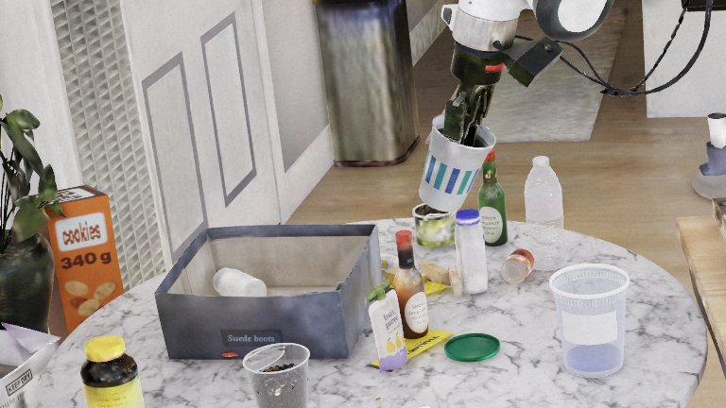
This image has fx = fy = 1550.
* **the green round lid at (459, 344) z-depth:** 8.0 ft.
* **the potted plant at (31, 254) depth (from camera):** 8.8 ft.
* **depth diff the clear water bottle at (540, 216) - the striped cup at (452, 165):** 1.1 ft.
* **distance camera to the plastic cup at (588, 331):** 7.4 ft.
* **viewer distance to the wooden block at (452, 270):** 8.7 ft.
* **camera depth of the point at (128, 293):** 9.1 ft.
